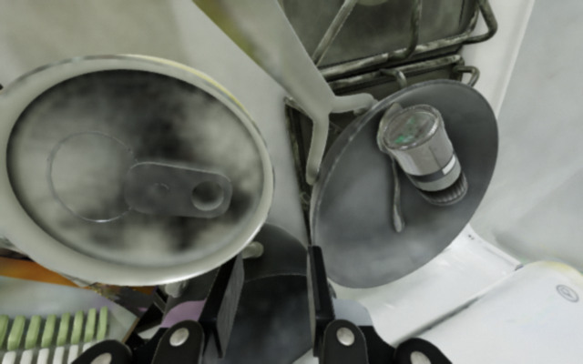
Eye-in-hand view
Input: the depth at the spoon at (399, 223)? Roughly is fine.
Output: Approximately 10 in.
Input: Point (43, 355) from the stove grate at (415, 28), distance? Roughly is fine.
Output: I get 14 in.
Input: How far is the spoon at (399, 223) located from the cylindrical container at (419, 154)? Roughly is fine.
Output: 5 in or so.
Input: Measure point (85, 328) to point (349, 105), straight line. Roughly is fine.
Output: 10 in or so.
